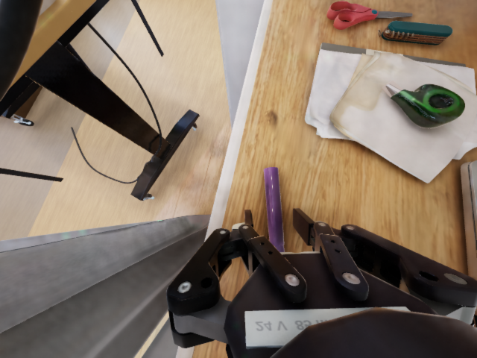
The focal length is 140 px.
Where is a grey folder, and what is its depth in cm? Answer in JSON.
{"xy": [329, 48], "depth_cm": 22.6}
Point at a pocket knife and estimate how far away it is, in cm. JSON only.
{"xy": [391, 33], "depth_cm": 22.3}
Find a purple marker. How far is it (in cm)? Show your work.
Location: (273, 193)
Endpoints: (270, 167), (277, 246)
Size in the image = √((277 - 270)² + (246 - 167)²) = 79 px
Real size ≈ 9.2 cm
Depth = focal length × real size / size in the image = 140 × 9.2 / 79 = 16.3 cm
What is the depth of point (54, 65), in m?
0.327
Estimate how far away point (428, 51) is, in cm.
22.7
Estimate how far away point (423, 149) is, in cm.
18.7
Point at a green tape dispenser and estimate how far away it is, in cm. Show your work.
Location: (431, 102)
Endpoints: (421, 127), (424, 84)
Size in the image = √((424 - 421)² + (127 - 84)²) = 43 px
Real size ≈ 5.6 cm
Depth = focal length × real size / size in the image = 140 × 5.6 / 43 = 18.2 cm
